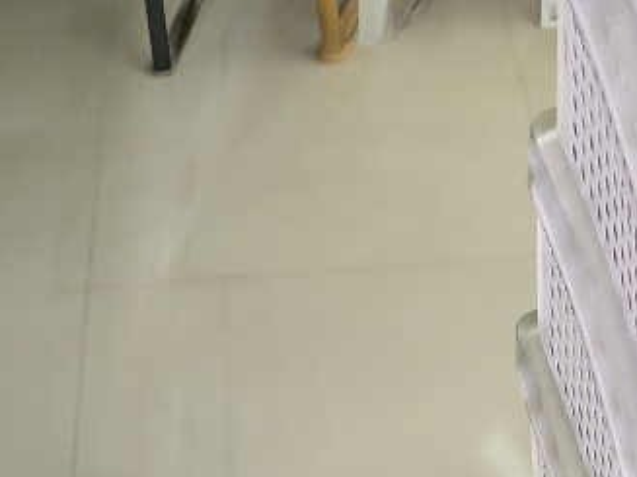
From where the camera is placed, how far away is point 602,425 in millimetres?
938

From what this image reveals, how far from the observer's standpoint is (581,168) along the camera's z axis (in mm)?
934

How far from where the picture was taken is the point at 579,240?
919mm

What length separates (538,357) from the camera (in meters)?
1.10

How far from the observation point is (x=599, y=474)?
98.0 centimetres
